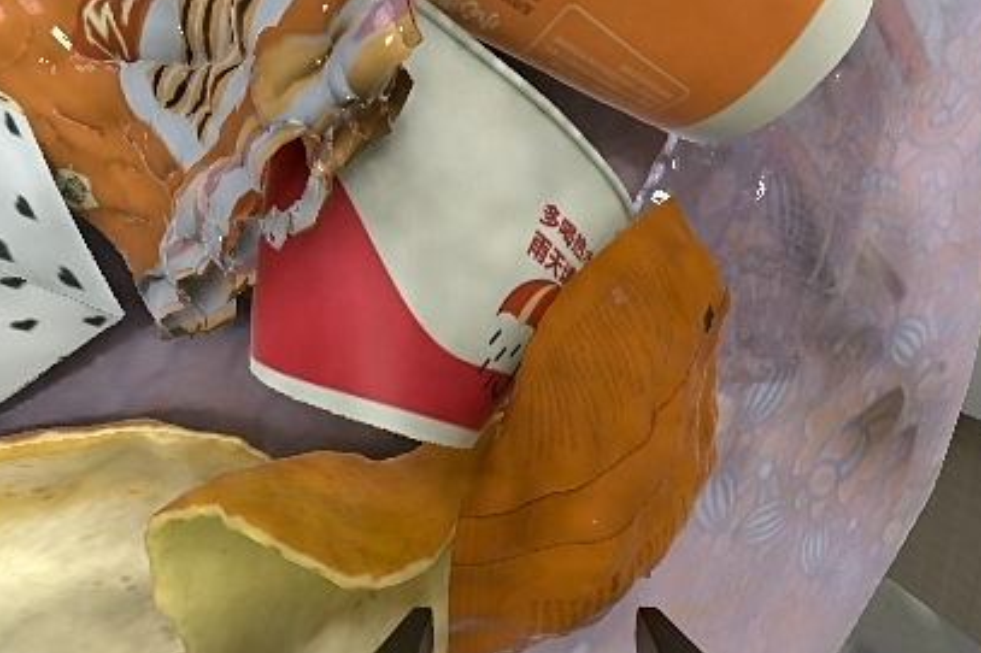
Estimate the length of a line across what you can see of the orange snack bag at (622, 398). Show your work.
Actual size ≈ 11.0 cm
Edge pixels: (519, 652), (691, 231)
Size in pixels = √((691 - 519)² + (652 - 231)²) = 455 px
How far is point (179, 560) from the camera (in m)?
0.095
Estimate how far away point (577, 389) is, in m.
0.103
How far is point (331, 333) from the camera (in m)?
0.084
